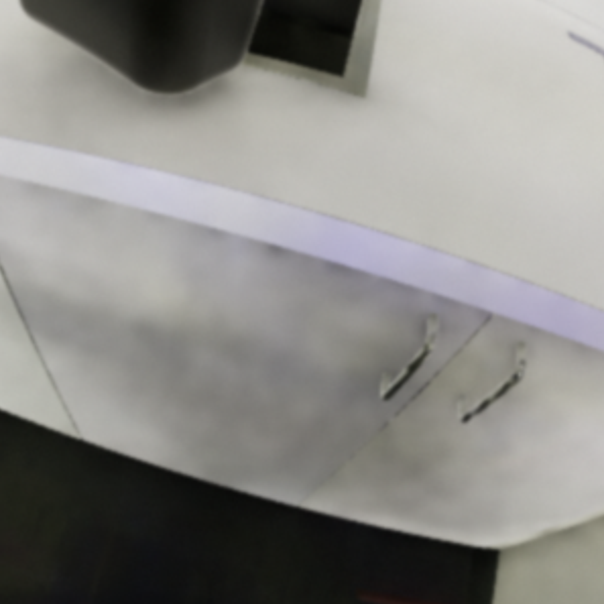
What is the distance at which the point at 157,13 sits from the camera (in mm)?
243

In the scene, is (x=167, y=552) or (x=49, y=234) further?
(x=167, y=552)

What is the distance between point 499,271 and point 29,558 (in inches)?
39.13

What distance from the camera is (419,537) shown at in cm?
104.9

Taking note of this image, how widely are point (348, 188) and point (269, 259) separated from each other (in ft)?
0.296

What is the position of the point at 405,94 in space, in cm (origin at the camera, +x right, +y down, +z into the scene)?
(8.4, -16.1, 38.5)

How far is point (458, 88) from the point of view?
412 mm

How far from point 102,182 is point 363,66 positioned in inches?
9.00

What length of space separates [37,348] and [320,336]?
39.0cm

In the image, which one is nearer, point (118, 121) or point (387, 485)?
point (118, 121)

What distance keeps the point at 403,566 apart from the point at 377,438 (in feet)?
1.949

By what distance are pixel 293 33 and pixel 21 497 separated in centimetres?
100.8

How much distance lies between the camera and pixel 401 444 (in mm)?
591

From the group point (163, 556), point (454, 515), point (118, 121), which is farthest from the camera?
point (163, 556)

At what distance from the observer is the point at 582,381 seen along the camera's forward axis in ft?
1.354

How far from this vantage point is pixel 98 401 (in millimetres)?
702

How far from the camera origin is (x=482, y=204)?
1.083 ft

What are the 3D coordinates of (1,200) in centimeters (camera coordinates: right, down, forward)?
(-24.2, -8.5, 37.2)

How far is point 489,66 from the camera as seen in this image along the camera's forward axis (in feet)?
1.490

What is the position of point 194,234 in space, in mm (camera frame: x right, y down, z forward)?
(-76, -48, 367)

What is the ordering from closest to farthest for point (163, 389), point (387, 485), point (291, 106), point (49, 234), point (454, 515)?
1. point (291, 106)
2. point (49, 234)
3. point (163, 389)
4. point (387, 485)
5. point (454, 515)

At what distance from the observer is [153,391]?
0.620 metres
